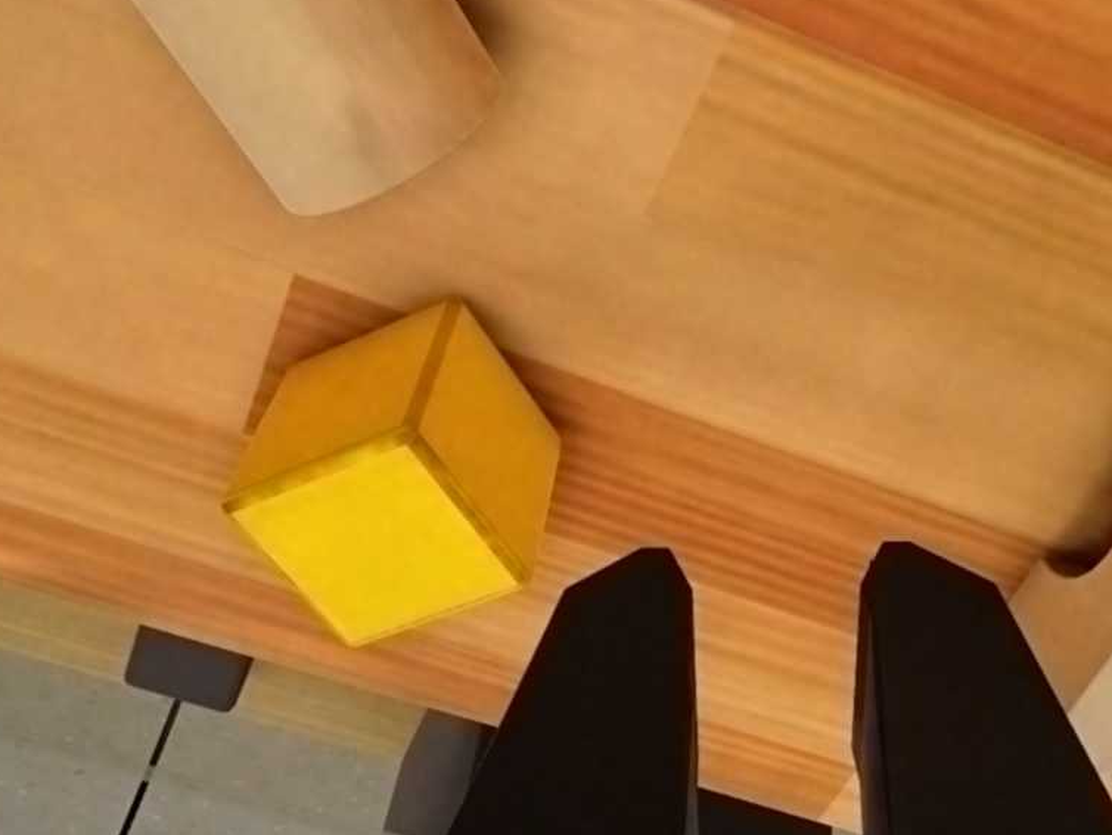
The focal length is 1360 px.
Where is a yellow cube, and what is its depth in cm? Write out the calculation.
Position in the image: (437, 500)
Edge pixels: (278, 570), (527, 390)
Span in the image = sqrt((527 - 278)^2 + (570 - 390)^2) = 307 px
Actual span: about 4.0 cm
Depth = focal length * actual span / span in the image = 1360 * 4.0 / 307 = 17.7 cm
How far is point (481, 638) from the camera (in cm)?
22.6
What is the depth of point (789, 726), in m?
0.24
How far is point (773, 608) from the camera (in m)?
0.22
